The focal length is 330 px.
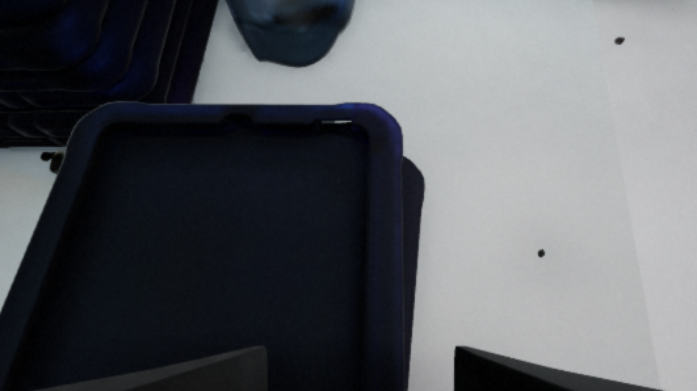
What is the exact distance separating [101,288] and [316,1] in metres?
0.216

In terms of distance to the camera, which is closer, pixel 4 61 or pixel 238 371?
pixel 238 371

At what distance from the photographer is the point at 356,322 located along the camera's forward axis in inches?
4.88

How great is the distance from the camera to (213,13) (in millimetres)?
275

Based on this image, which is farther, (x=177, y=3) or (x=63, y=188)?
(x=177, y=3)

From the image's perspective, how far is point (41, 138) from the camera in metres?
0.228

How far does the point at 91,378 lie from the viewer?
0.410 feet

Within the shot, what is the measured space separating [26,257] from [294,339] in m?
0.106

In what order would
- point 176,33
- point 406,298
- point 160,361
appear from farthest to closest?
point 176,33, point 406,298, point 160,361

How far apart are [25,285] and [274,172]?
9.9cm

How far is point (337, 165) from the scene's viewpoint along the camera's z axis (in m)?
0.153

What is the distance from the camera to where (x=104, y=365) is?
0.126 m

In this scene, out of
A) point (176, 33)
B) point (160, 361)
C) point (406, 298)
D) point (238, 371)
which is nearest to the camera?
point (238, 371)

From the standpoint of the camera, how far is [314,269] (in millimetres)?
134

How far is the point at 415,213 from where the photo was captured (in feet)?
0.533

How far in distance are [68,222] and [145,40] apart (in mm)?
120

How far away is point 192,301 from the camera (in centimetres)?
13.3

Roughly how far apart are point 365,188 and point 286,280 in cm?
5.2

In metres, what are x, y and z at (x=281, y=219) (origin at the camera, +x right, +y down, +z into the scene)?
(-0.028, 0.011, 0.144)

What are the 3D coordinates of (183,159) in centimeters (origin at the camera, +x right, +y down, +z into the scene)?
(-7.7, -1.6, 16.1)

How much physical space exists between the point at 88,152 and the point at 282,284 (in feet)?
0.335

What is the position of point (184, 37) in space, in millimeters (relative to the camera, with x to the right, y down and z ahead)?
(-117, -113, 250)

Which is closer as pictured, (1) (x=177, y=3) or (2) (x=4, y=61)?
(2) (x=4, y=61)
